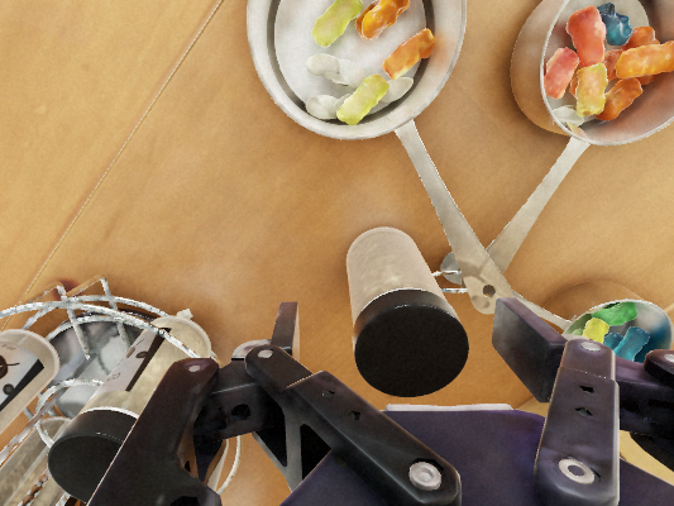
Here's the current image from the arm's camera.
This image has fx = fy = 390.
**Question:** From the camera, how far is pixel (84, 492) (millimetres)? Answer in JSON.
**Answer:** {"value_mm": 163}

**Question:** Distance from camera: which is greater, pixel (493, 118) or the spice jar at (372, 277)? Answer in JSON.
**Answer:** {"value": "pixel (493, 118)"}

**Question:** Depth-wise, the lime jelly sweet at (337, 19) or pixel (301, 382): which comes first? Answer in JSON.
**Answer:** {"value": "pixel (301, 382)"}

**Question:** Of pixel (372, 57) and pixel (445, 254), which has the smaller depth? Answer in JSON.
**Answer:** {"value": "pixel (372, 57)"}

